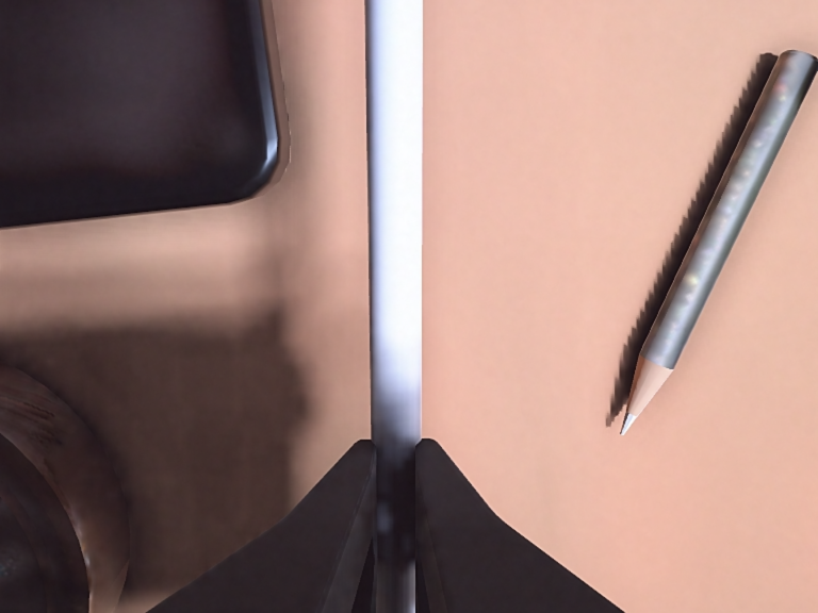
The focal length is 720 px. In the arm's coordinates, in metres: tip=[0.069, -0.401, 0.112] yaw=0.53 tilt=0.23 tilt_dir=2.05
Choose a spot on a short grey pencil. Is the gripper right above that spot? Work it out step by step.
Short grey pencil: at (784, 93)
Going straight down, the gripper lands at: (397, 386)
Gap right in the image ≈ 0.072 m
Gap up in the image ≈ 0.060 m
Image right, in the arm's axes = (cos(yaw), sin(yaw)) = (cos(0.53), sin(0.53)) = (0.863, 0.506)
Image up, in the arm's axes = (-sin(yaw), cos(yaw)) = (-0.506, 0.863)
Move = gap right * image right + gap up * image up = 0.072 * (0.863, 0.506) + 0.060 * (-0.506, 0.863) = (0.032, 0.088) m
New position = tip + move = (0.069, -0.401) + (0.032, 0.088) = (0.101, -0.313) m
Distance to move = sqrt(0.032^2 + 0.088^2) = 0.094 m
Lined up (within 0.02 m)? 0.094 >= 0.02, so no
